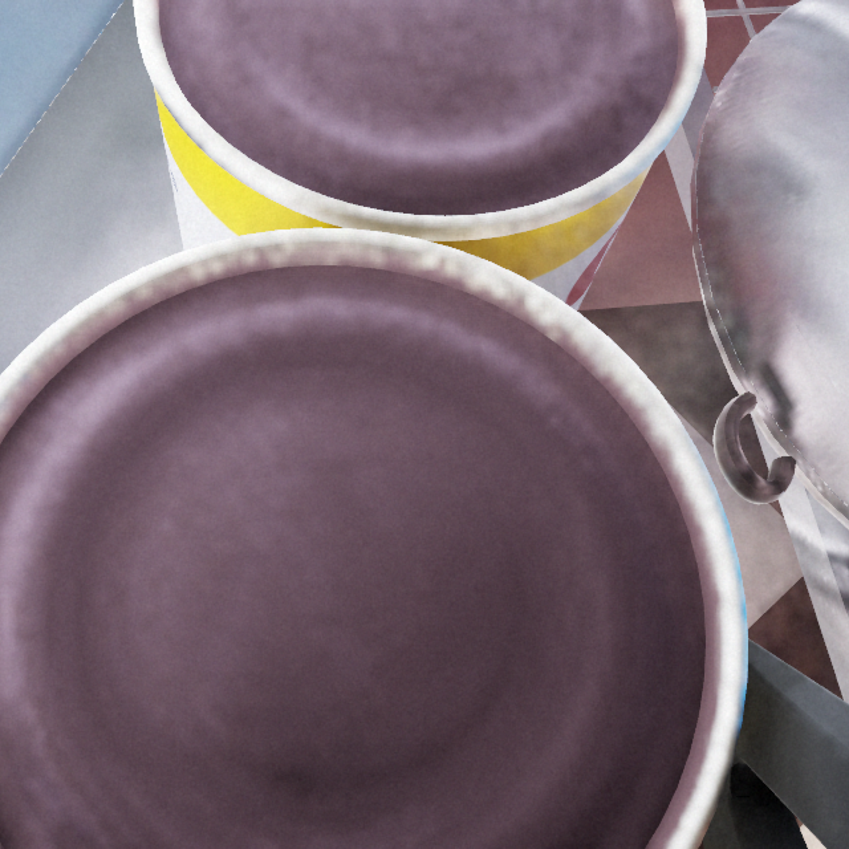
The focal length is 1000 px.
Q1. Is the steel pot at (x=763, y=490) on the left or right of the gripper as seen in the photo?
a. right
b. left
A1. a. right

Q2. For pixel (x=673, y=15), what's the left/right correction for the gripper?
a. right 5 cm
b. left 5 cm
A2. a. right 5 cm

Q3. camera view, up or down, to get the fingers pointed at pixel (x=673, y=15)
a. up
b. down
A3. a. up

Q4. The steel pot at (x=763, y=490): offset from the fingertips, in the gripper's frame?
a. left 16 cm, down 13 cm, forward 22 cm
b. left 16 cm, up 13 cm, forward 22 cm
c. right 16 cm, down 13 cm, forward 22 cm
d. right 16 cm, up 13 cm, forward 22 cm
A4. c. right 16 cm, down 13 cm, forward 22 cm

